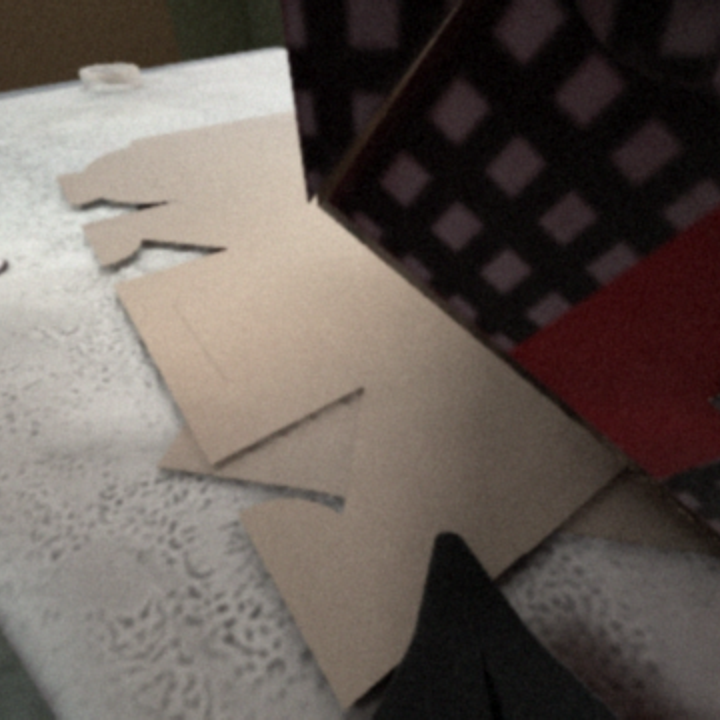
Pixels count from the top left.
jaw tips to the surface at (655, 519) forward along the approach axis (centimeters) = 3.4
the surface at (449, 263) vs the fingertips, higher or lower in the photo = higher
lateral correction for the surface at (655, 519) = right
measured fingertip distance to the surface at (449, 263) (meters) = 0.058
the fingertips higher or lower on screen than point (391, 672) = higher
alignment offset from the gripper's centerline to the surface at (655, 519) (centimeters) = 6.4 right and 2.1 down
